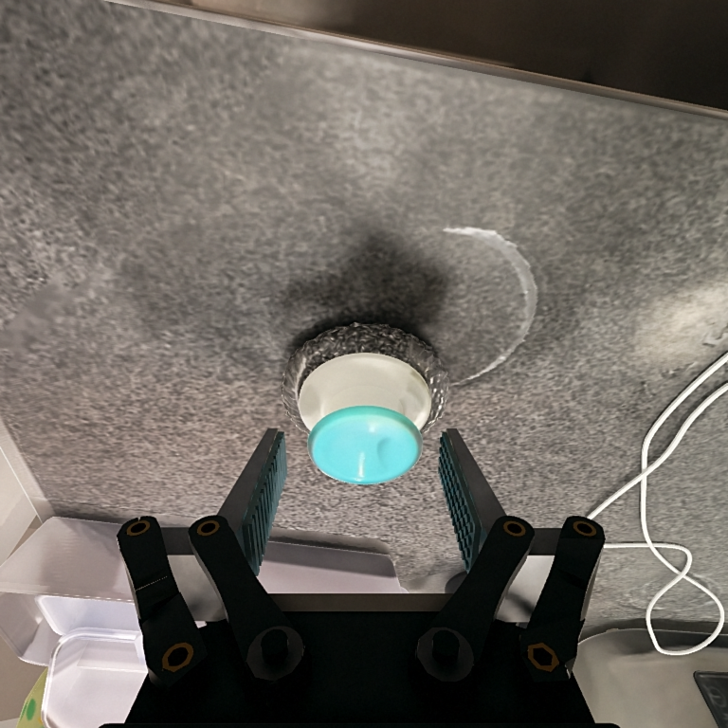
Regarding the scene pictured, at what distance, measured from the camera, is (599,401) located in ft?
0.790

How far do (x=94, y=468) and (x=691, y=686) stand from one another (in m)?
0.546

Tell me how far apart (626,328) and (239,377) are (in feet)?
0.658

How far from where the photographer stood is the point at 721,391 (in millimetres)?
231

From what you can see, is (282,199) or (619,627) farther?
(619,627)

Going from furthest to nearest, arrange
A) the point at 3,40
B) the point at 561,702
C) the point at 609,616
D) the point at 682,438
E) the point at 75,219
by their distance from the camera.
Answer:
the point at 609,616, the point at 682,438, the point at 75,219, the point at 3,40, the point at 561,702

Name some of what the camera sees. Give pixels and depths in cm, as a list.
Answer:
- round scrubber (349, 409): 18.1 cm
- white cable (664, 590): 36.7 cm

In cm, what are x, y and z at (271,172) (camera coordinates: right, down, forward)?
(-3.6, -7.4, 16.4)

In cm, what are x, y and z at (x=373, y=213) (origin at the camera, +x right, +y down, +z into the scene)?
(0.4, -6.2, 17.3)

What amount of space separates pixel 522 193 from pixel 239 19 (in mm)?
117

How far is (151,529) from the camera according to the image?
4.76 inches

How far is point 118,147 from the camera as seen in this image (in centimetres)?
15.8

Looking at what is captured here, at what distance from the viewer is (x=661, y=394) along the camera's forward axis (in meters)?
0.237

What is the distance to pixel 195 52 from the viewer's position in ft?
0.459

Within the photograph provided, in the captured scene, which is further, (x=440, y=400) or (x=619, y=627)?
(x=619, y=627)

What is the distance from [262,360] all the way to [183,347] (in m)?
0.040

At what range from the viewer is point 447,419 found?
0.250 metres

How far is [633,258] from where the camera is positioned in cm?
18.6
